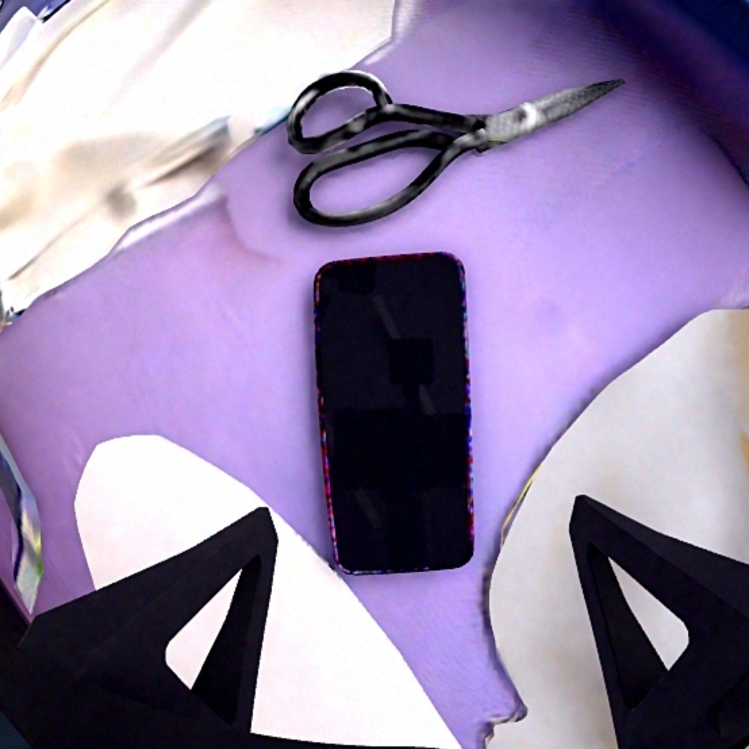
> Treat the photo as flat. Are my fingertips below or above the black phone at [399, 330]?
Below.
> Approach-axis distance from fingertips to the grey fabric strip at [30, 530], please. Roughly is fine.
0.05 meters.
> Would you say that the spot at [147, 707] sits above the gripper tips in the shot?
No.
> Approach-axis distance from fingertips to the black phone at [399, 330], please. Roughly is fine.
0.10 meters.
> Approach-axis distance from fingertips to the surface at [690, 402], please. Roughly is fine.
0.08 meters.
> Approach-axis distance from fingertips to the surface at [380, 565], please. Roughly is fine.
0.05 meters.
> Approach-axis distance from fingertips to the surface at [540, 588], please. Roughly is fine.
0.05 meters.
